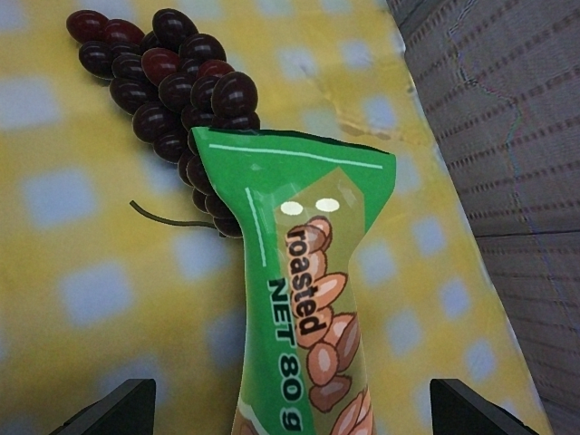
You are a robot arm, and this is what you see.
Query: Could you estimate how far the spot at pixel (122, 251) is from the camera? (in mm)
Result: 135
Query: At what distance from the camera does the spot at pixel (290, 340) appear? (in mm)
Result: 96
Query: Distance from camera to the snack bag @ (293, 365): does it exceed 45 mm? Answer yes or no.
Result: Yes.
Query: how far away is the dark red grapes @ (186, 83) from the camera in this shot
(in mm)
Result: 119
